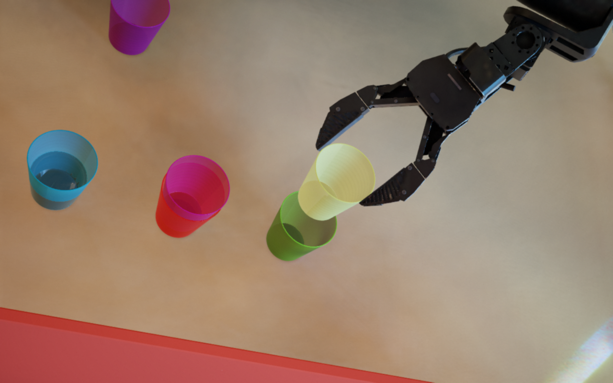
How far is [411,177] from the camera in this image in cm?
86.9

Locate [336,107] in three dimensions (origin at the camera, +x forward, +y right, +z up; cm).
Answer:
(88.3, 3.4, 9.5)

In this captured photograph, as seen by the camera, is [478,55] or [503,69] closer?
[478,55]

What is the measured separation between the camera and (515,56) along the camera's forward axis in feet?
2.733

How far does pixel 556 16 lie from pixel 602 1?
0.052 m

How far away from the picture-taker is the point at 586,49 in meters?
0.844

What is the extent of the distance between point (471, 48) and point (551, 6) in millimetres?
158

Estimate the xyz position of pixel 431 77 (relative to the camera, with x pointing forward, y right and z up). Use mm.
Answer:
(853, 137, 124)

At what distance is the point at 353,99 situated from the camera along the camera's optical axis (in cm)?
88.1

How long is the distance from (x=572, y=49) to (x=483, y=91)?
168 mm

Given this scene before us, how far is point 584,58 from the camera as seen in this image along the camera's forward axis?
878 mm

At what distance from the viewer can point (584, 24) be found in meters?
0.860

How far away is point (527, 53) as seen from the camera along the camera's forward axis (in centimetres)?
83.2

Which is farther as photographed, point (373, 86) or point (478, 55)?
point (373, 86)

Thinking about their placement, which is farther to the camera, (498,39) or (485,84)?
(498,39)

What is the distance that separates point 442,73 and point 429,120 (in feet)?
0.175

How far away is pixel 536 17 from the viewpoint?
850 mm
